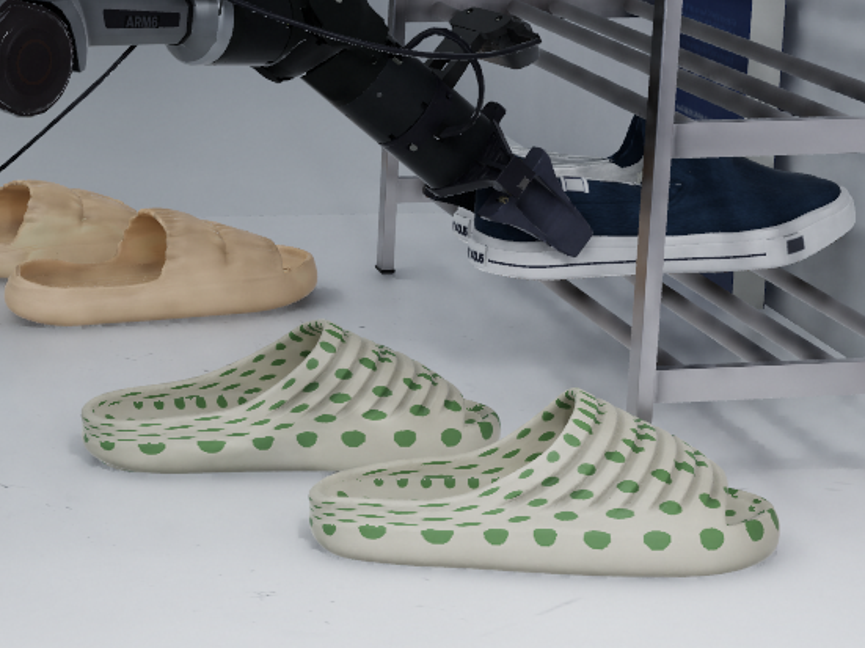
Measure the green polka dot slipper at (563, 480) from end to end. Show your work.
Actual span ≈ 21.5 cm
Edges: (340, 471), (734, 488)
Span in pixels = √((734 - 340)² + (488 - 471)²) = 394 px
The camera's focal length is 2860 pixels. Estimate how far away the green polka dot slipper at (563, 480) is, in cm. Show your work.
Distance = focal length · actual span / span in pixels = 2860 · 21.5 / 394 = 156.1 cm
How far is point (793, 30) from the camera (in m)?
2.093
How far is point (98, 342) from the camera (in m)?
2.018
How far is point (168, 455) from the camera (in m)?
1.684
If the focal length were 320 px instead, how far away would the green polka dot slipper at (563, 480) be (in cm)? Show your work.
Distance = focal length · actual span / span in pixels = 320 · 21.5 / 394 = 17.5 cm
